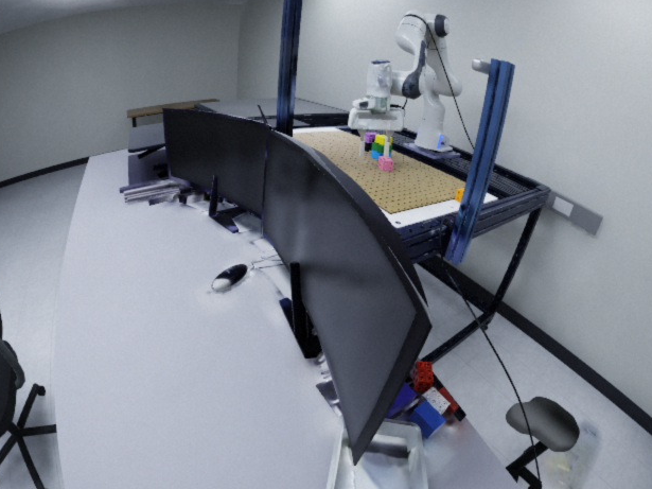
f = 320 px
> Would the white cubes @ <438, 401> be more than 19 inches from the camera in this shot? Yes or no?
Yes
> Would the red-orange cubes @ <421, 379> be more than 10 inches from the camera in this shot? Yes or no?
Yes
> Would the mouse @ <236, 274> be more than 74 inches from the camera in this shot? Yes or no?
No
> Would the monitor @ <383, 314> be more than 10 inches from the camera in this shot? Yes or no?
Yes
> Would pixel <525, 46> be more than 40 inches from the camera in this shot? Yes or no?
Yes
